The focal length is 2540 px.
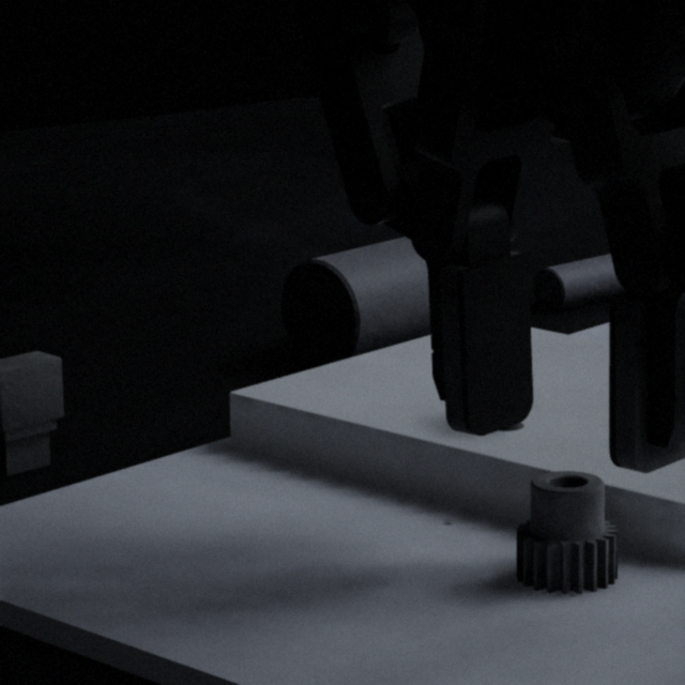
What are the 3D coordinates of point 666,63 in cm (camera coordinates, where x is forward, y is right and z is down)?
(50.3, 6.4, -5.5)

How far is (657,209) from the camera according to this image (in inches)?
19.95

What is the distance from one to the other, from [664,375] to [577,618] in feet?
0.183

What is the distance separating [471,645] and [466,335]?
7.0cm

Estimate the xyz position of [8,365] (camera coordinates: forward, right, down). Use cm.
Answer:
(65.2, -8.6, 0.6)

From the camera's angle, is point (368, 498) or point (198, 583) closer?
point (198, 583)

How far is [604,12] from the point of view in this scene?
1.646ft

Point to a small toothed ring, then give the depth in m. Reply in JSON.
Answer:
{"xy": [567, 510], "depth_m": 0.545}

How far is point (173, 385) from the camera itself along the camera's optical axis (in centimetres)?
74.1

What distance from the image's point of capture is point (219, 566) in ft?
1.863

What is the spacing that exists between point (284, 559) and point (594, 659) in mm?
90

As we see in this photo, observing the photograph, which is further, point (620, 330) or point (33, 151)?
point (33, 151)

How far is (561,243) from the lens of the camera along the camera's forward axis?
92.3cm

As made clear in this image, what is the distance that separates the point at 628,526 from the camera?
572 millimetres

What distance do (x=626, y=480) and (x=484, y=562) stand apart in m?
0.039

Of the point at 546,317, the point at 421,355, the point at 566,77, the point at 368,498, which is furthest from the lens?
the point at 546,317

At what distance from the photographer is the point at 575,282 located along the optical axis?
0.819 m

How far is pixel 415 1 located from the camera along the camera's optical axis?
1.763 ft
